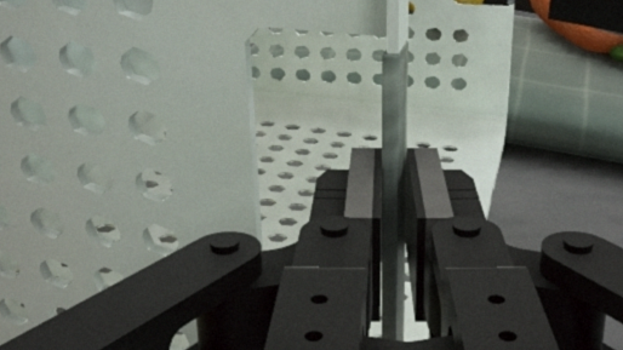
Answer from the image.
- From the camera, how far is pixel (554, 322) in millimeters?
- 147 millimeters.
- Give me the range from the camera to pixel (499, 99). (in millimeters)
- 526 millimeters.
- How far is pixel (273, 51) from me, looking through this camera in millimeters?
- 1159 millimeters.
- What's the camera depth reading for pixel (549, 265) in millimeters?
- 145 millimeters.
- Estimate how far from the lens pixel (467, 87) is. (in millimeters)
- 527 millimeters.
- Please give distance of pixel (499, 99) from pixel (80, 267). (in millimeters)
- 345 millimeters.
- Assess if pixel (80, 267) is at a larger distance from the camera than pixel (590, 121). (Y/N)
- N.
